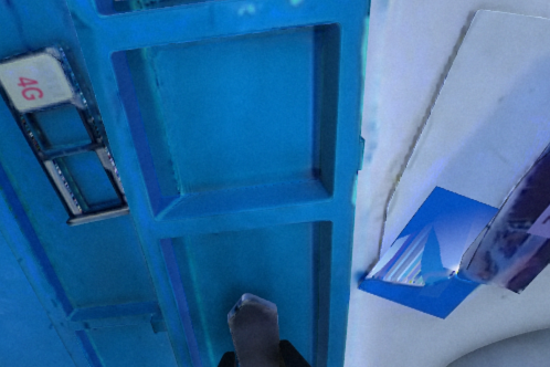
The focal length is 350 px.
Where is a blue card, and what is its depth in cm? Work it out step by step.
Pixel: (454, 220)
Opposite edges: (403, 304), (482, 203)
Size in the image = sqrt((482 - 403)^2 + (304 - 203)^2) = 128 px
Actual size ≈ 3.8 cm
Distance from the camera = focal length * actual size / size in the image = 350 * 3.8 / 128 = 10.4 cm
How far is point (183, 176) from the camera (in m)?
0.086
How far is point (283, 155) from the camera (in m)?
0.084
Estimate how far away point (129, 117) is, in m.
0.070
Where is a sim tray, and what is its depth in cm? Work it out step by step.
Pixel: (28, 83)
Opposite edges: (21, 53), (97, 221)
Size in the image = sqrt((97 - 21)^2 + (221 - 53)^2) = 184 px
Actual size ≈ 3.8 cm
Distance from the camera = focal length * actual size / size in the image = 350 * 3.8 / 184 = 7.2 cm
